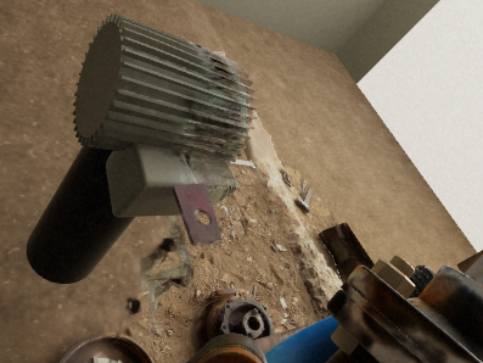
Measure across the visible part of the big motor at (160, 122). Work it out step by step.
Physical size ≈ 35.3 cm
Endpoints: (126, 216), (190, 42)
Size in pixels = √((190 - 126)² + (216 - 42)²) = 185 px
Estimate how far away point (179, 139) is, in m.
0.80
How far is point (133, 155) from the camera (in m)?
0.78
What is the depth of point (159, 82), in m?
0.76
